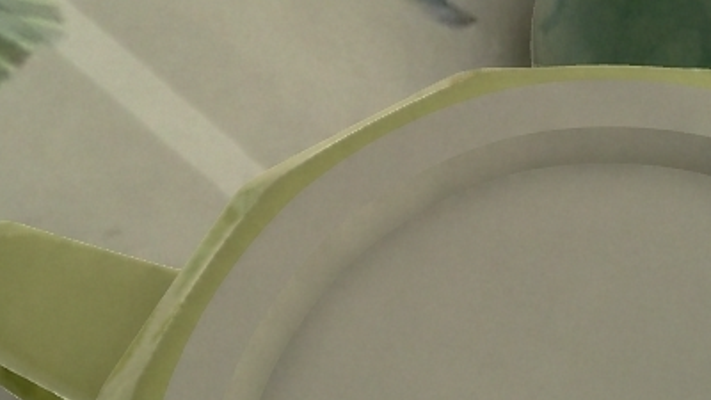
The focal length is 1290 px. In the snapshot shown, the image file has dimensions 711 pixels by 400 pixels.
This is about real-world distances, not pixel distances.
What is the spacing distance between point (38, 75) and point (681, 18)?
12.5 cm

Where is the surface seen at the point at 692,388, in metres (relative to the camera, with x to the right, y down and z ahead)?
(0.021, 0.012, 0.078)

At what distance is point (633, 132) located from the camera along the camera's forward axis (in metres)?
0.08

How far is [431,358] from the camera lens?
8.0 cm

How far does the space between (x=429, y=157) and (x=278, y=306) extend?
0.54 inches

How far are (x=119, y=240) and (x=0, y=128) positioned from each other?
32mm

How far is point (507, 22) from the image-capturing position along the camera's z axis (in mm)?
287

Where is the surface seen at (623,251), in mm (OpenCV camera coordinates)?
(17, 3, 82)

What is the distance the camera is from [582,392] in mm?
79

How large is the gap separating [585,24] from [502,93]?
0.15m

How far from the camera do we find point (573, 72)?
0.09 meters

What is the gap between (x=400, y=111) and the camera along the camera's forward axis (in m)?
0.09

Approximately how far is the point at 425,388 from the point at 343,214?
1.2cm

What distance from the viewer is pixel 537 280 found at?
0.08 meters

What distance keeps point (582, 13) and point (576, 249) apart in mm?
160

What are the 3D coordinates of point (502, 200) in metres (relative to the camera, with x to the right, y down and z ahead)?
(0.010, 0.000, 0.084)

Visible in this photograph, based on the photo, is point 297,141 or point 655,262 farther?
point 297,141

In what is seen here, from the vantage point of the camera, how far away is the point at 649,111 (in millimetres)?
83

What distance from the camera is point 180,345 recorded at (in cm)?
7.9
